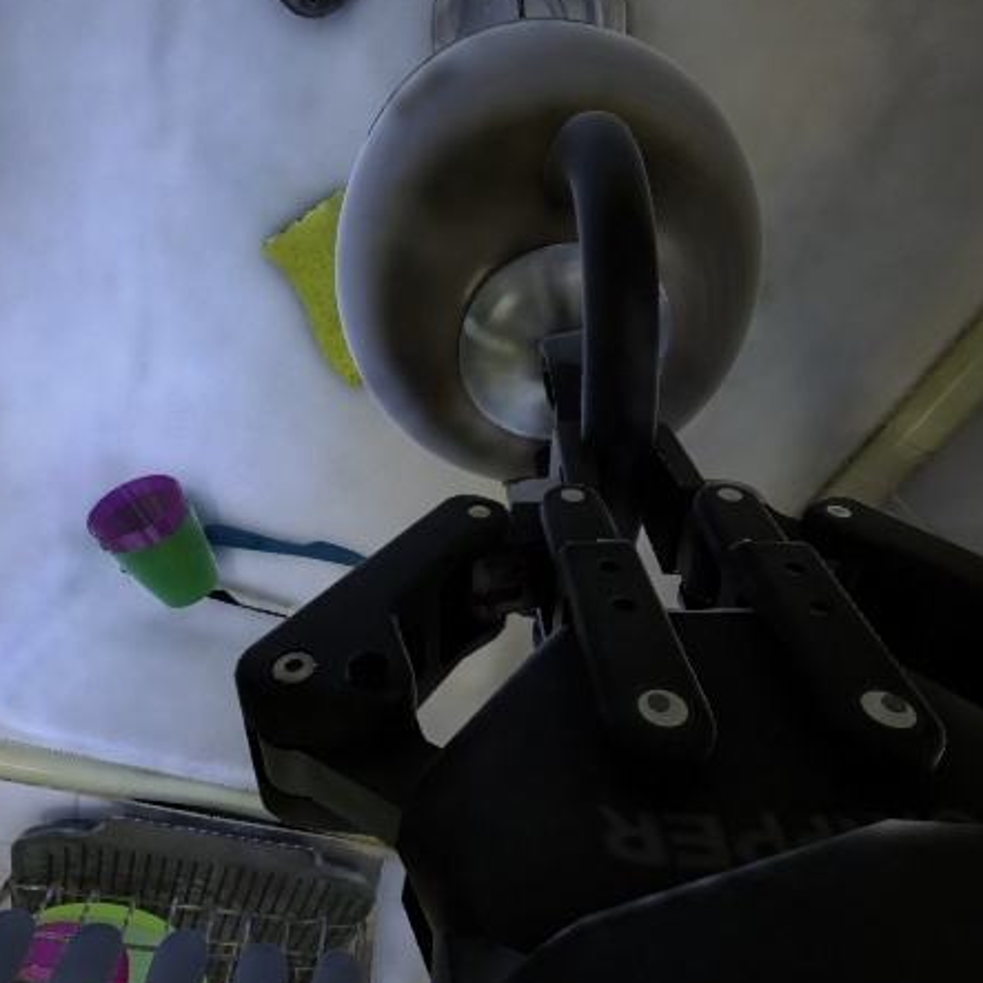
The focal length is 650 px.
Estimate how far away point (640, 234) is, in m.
0.140
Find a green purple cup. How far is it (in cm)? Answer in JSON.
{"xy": [116, 513], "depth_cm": 55.9}
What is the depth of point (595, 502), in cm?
12.1
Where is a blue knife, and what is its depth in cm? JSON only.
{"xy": [262, 544], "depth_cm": 59.7}
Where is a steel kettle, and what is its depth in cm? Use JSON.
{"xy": [515, 100], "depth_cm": 21.3}
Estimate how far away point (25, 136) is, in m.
0.315
